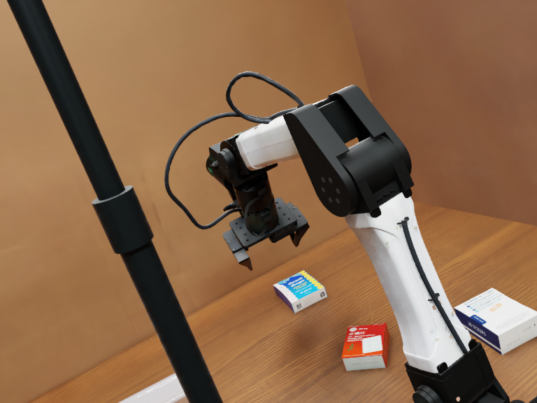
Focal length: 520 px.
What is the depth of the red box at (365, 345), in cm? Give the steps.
Physical size: about 7.8 cm
Edge pixels: (343, 348), (388, 344)
Size in the image = sqrt((388 - 343)^2 + (348 - 344)^2) = 45 px
Distance = focal length * physical size / size in the image = 520 * 7.8 / 45 = 90.1 cm
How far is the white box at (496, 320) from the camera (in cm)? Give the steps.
Physical size: about 9.5 cm
Edge pixels: (472, 334), (524, 305)
Size in the image = sqrt((524 - 472)^2 + (334 - 305)^2) = 60 px
Distance = focal length * physical size / size in the image = 520 * 9.5 / 60 = 82.3 cm
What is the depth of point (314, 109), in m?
0.555
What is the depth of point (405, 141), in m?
1.372
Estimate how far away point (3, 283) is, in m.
1.079
